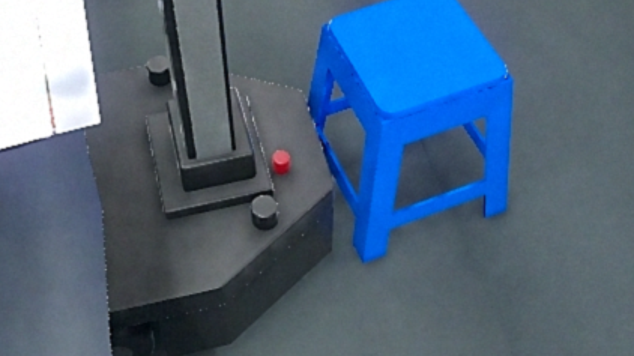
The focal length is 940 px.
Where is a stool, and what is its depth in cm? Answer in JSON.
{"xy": [410, 80], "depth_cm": 183.8}
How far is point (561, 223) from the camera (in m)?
2.129
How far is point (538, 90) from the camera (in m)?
2.385
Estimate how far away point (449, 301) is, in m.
2.017
